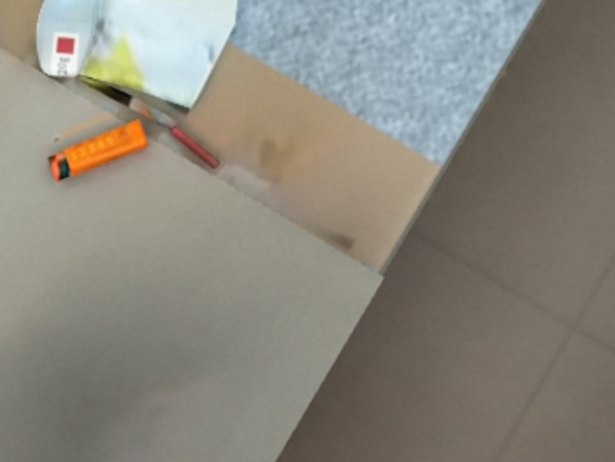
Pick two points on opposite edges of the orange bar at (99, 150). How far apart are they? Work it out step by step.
Real size ~ 8.3 cm
Opposite edges: (51, 170), (143, 132)
Apparent size = sqrt((143 - 51)**2 + (170 - 132)**2) = 100 px
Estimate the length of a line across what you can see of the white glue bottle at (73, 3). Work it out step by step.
Real size ~ 4.4 cm
Opposite edges: (44, 0), (96, 7)
Apparent size = sqrt((96 - 44)**2 + (7 - 0)**2) = 52 px
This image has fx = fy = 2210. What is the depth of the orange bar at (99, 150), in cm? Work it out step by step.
Depth = focal length * real size / apparent size = 2210 * 8.3 / 100 = 183.4 cm
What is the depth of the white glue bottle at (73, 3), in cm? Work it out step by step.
Depth = focal length * real size / apparent size = 2210 * 4.4 / 52 = 187.0 cm
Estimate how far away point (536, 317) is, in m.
2.457
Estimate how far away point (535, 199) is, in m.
2.481
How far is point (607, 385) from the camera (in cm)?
243.3
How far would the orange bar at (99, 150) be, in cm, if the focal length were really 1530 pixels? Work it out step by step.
Depth = focal length * real size / apparent size = 1530 * 8.3 / 100 = 127.0 cm
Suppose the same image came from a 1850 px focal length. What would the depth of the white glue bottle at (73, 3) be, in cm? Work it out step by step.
Depth = focal length * real size / apparent size = 1850 * 4.4 / 52 = 156.5 cm
